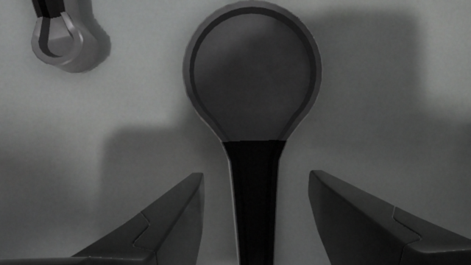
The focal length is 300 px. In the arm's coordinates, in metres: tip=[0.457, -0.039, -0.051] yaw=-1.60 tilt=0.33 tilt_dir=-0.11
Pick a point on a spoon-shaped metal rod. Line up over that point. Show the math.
Spoon-shaped metal rod: pixel (273, 57)
Where the gripper would land: (253, 179)
Gap right in the picture ≈ 0.010 m
Gap up in the picture ≈ 0.048 m
Picture right, in the arm's axes = (cos(yaw), sin(yaw)) = (cos(-1.60), sin(-1.60)) = (-0.029, -1.000)
Picture up, in the arm's axes = (-sin(yaw), cos(yaw)) = (1.000, -0.029)
Move = gap right × picture right + gap up × picture up = 0.010 × (-0.029, -1.000) + 0.048 × (1.000, -0.029) = (0.048, -0.011) m
Target = tip + move = (0.457, -0.039) + (0.048, -0.011) = (0.505, -0.050) m
Distance to move = √(0.048² + (-0.011)²) = 0.049 m
Lined up to begin with (within 0.02 m)? 0.049 ≥ 0.02, so no
